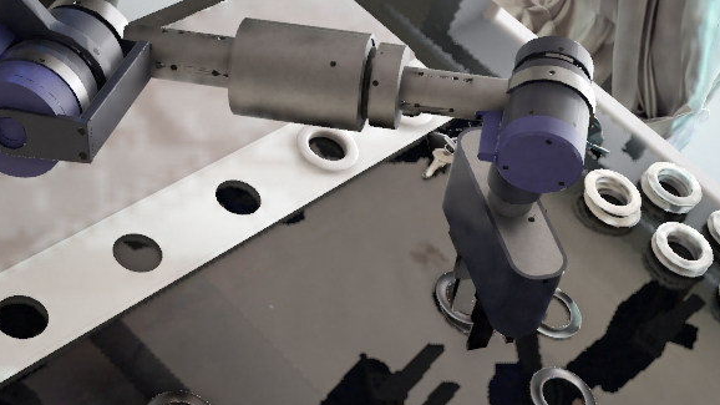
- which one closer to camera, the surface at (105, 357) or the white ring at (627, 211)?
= surface at (105, 357)
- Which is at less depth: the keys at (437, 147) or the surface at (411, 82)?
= surface at (411, 82)
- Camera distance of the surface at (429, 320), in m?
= 1.22
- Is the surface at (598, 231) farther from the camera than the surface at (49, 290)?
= Yes
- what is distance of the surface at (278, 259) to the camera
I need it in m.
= 1.21
